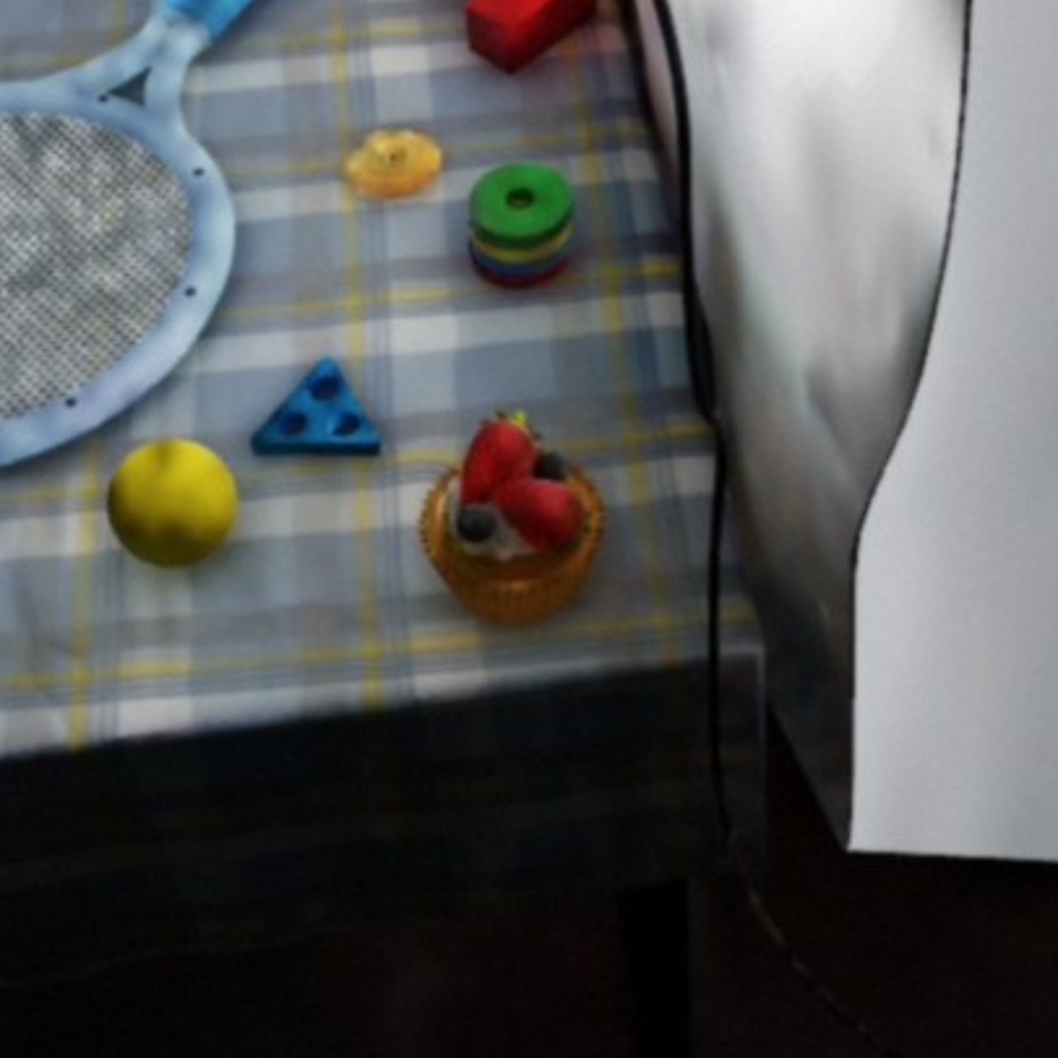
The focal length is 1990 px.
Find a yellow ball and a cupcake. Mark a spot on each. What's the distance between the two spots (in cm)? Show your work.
Yellow ball: pixel (160, 522), depth ≈ 74.7 cm
Cupcake: pixel (517, 558), depth ≈ 72.0 cm
Offset in the image plane ≈ 13.4 cm
Depth offset = 74.7 − 72.0 = 2.7 cm
Total distance = √(offset in the image plane² + depth offset²) = √(13.4² + 2.7²) = 13.7 cm
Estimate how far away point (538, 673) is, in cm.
73.7
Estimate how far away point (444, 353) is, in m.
0.840
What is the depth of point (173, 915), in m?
0.836
